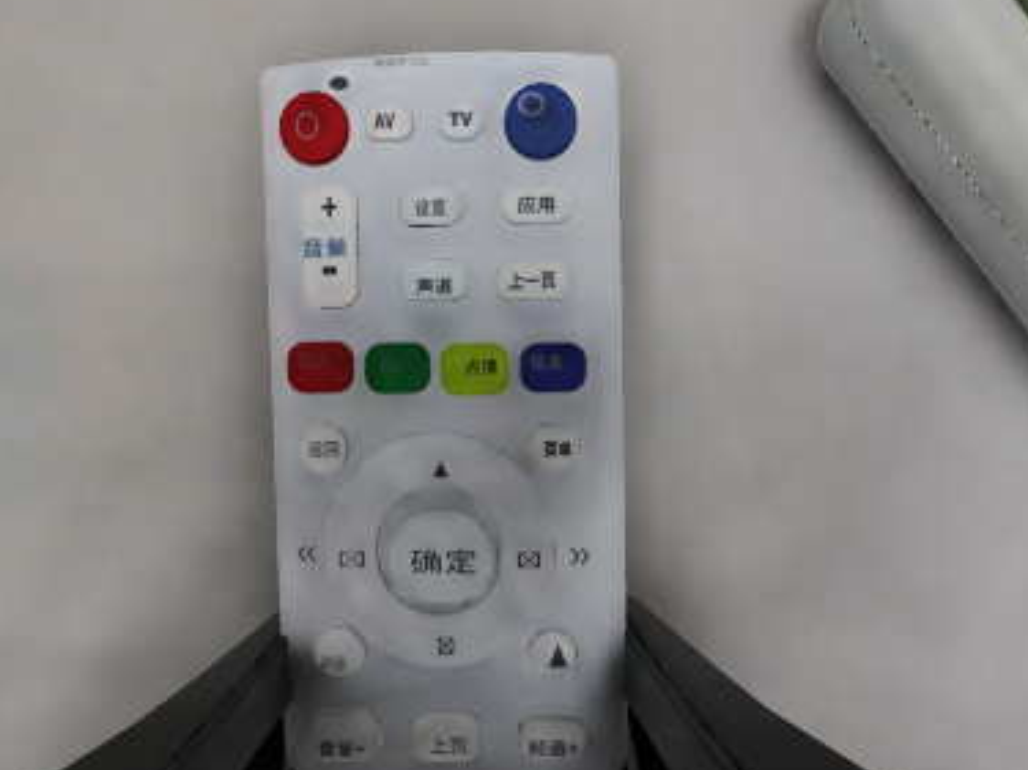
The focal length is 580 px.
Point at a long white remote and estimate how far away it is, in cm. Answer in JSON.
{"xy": [398, 617], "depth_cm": 7.8}
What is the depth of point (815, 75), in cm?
9.8
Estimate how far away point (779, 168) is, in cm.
9.8
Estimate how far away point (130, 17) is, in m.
0.100
